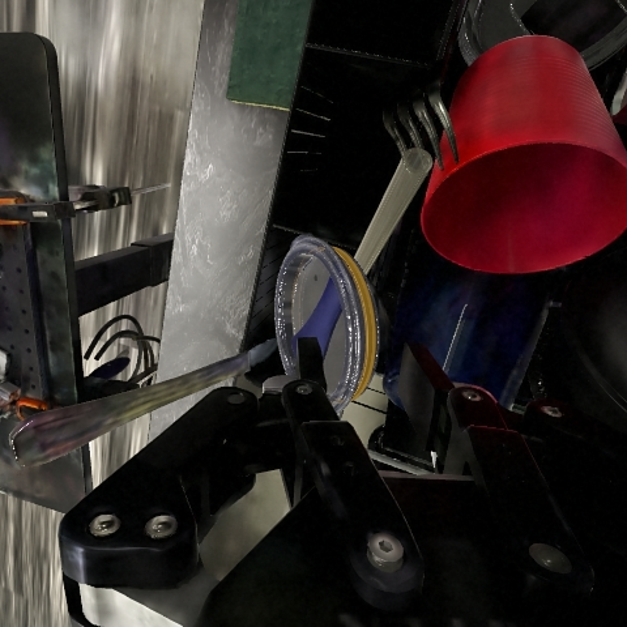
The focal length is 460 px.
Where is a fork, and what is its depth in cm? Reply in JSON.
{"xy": [408, 89], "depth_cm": 18.9}
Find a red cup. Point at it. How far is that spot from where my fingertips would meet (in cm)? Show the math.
Where the fingertips would meet: pixel (357, 363), depth ≈ 17.3 cm
Red cup: pixel (541, 216), depth ≈ 21.8 cm
Ahead = object depth − fingertip depth = 21.8 − 17.3 = 4.5 cm
Right of the fingertips ≈ 9.6 cm
Down from the fingertips ≈ -6.5 cm
Distance = √(ahead² + right² + down²) = √(4.5² + 9.6² + (-6.5)²) = 12.4 cm
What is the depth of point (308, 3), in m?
0.33
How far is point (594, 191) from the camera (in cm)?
19.8
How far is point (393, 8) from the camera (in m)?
0.28
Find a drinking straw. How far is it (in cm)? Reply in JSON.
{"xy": [402, 187], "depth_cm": 15.6}
